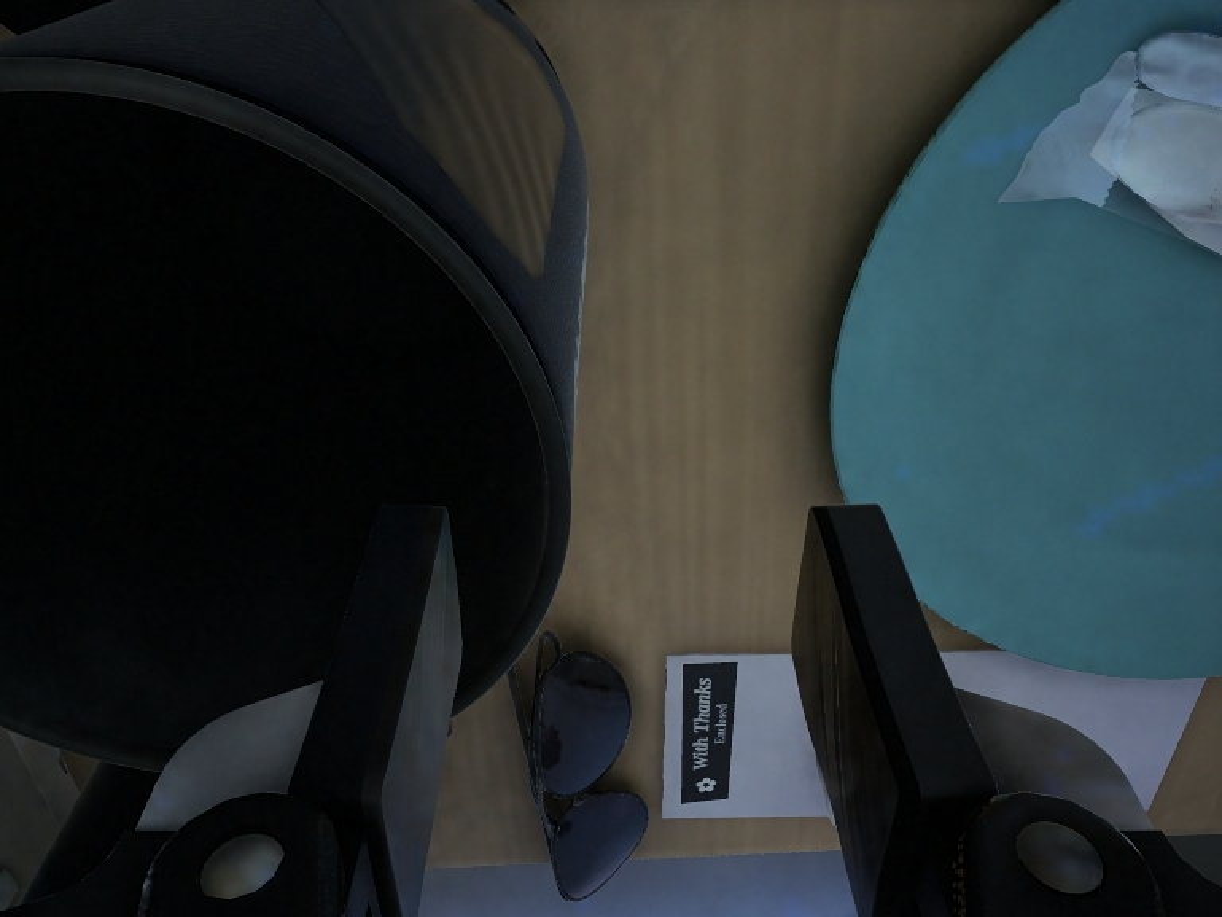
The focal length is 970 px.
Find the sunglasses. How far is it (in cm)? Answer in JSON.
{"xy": [572, 726], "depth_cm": 36.8}
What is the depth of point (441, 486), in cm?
20.0
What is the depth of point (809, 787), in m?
0.416
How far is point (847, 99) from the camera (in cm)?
26.7
